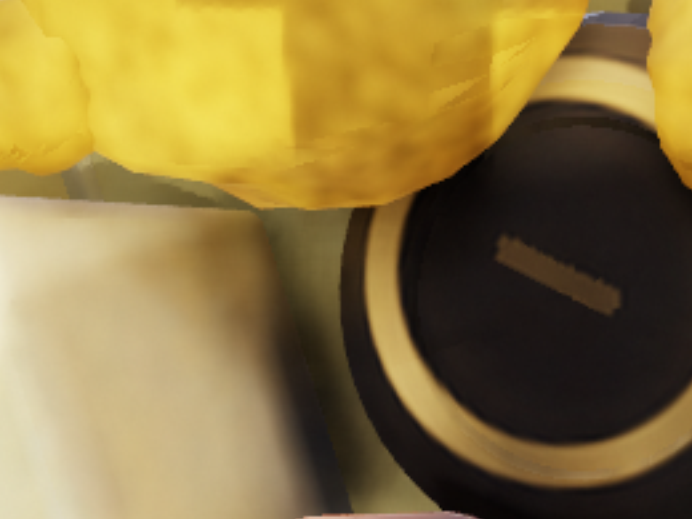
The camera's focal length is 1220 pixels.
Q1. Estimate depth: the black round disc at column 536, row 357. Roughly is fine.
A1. 6 inches.

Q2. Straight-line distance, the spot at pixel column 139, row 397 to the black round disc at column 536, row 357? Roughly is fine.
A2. 2 inches.

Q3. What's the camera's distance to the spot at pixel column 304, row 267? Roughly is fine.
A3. 7 inches.

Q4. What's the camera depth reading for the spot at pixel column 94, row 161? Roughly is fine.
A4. 8 inches.

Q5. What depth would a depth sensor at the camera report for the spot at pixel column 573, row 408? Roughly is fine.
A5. 6 inches.

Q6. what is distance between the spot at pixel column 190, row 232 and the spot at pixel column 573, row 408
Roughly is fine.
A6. 2 inches.

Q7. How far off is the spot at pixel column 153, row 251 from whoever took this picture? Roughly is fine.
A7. 6 inches.

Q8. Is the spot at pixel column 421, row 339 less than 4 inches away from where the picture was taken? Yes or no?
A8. No.

